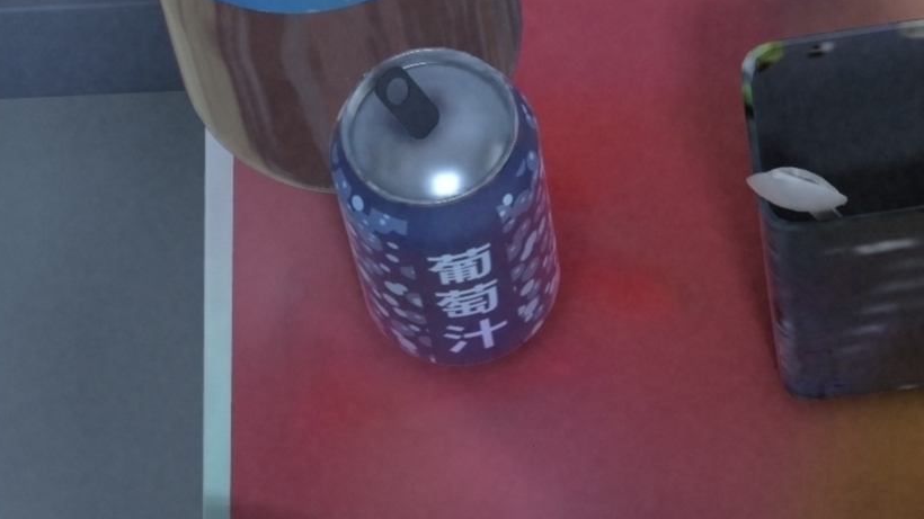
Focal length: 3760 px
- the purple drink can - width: 0.063 meters
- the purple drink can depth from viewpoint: 1.129 meters
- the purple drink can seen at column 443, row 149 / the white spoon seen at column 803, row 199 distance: 0.120 meters
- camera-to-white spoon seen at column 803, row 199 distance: 1.066 meters
